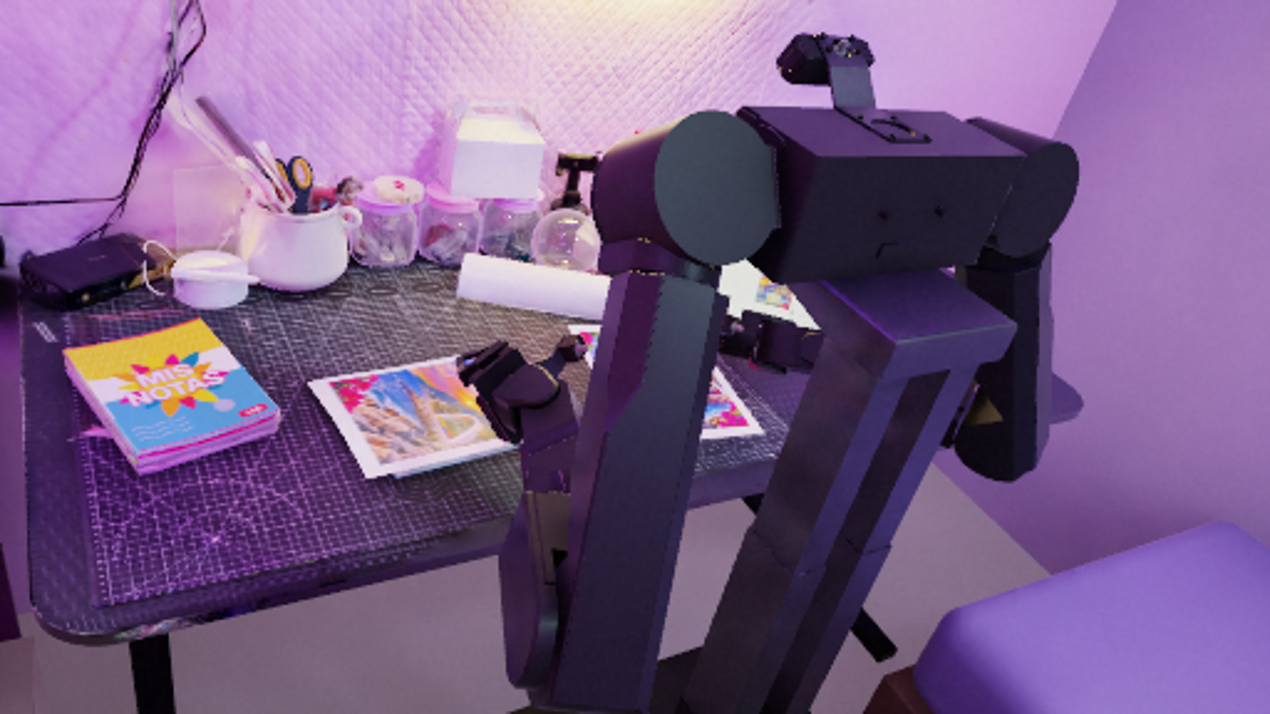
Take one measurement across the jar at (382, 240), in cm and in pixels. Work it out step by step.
True size ~ 8.6 cm
Opposite edges: (379, 267), (386, 216)
Apparent size = sqrt((386 - 379)**2 + (267 - 216)**2) = 51 px
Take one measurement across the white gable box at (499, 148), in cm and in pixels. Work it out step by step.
True size ~ 16.6 cm
Opposite edges: (441, 148), (543, 148)
Apparent size = 543 - 441 = 102 px
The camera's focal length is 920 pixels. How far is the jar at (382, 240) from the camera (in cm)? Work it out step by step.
Distance = focal length * true size / apparent size = 920 * 8.6 / 51 = 155.1 cm
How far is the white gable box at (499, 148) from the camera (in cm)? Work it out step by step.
Distance = focal length * true size / apparent size = 920 * 16.6 / 102 = 149.7 cm
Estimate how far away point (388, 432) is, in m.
1.146
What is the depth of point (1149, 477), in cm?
214.0
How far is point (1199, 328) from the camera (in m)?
2.010
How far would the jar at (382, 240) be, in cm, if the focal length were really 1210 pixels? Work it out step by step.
Distance = focal length * true size / apparent size = 1210 * 8.6 / 51 = 204.0 cm
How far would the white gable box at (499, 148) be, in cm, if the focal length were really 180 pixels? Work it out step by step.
Distance = focal length * true size / apparent size = 180 * 16.6 / 102 = 29.3 cm
